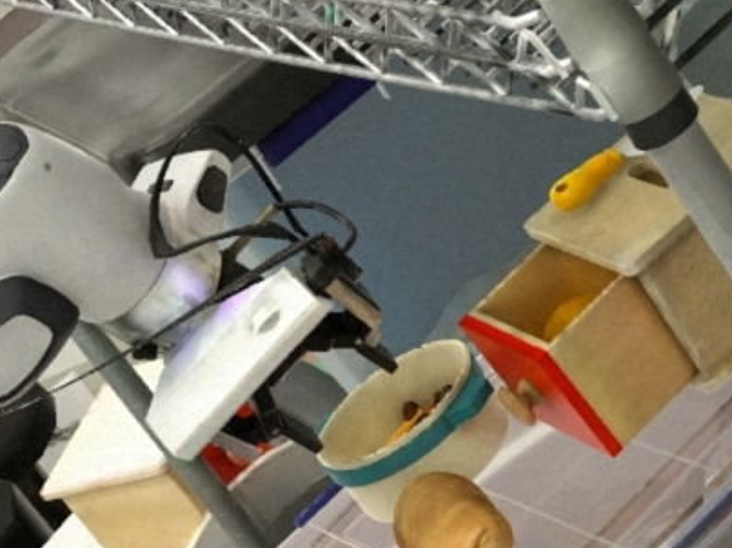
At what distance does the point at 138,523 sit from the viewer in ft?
9.52

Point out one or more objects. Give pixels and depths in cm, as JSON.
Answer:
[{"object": "light brown oval food", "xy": [478, 538], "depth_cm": 201.9}]

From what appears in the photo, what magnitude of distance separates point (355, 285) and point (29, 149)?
0.874ft

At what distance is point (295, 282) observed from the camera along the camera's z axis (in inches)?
77.64

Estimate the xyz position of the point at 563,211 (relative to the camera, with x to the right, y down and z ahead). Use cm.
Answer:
(12.9, -4.1, 214.7)

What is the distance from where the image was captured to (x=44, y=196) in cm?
192.8

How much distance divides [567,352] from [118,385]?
0.75 m

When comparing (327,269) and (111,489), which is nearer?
(327,269)

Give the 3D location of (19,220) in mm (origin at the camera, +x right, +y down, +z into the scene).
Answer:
(-203, -31, 1925)

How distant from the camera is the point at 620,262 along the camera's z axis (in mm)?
2055

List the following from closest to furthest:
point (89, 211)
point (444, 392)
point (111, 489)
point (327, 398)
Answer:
1. point (89, 211)
2. point (444, 392)
3. point (327, 398)
4. point (111, 489)

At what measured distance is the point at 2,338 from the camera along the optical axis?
6.416 ft

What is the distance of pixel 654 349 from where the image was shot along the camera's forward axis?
2.08 m

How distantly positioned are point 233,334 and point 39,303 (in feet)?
0.39

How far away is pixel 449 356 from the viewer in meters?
2.24

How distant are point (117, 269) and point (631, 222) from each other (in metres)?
0.34

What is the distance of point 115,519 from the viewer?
2913 millimetres

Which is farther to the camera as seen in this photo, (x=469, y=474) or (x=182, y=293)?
(x=469, y=474)
